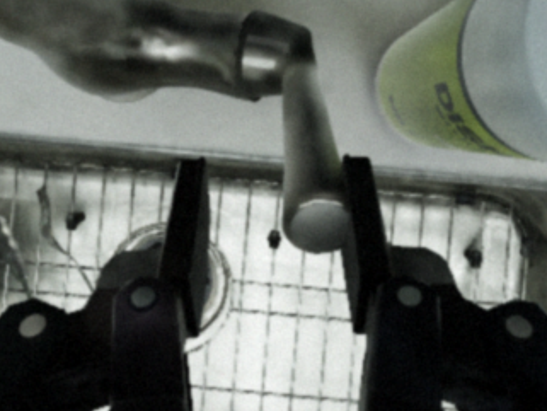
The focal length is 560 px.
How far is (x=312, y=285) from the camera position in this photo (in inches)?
21.80

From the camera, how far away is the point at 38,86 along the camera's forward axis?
0.29 meters

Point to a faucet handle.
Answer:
(292, 58)

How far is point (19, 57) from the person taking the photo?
0.28 m

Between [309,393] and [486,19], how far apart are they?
0.48m

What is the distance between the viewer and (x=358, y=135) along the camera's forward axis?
0.29 metres

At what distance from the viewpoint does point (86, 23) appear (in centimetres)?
18.5

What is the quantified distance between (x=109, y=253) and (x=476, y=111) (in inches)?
17.88

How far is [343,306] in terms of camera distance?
1.825 feet

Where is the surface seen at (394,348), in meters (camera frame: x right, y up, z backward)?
(0.020, -0.024, -0.098)

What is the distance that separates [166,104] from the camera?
28.8 centimetres

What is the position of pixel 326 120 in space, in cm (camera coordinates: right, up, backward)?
(1.6, 2.6, -16.4)

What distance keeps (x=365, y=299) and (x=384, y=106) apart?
0.554ft

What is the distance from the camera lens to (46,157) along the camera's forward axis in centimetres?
52.5

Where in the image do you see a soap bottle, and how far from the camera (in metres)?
(513, 50), 0.121 metres
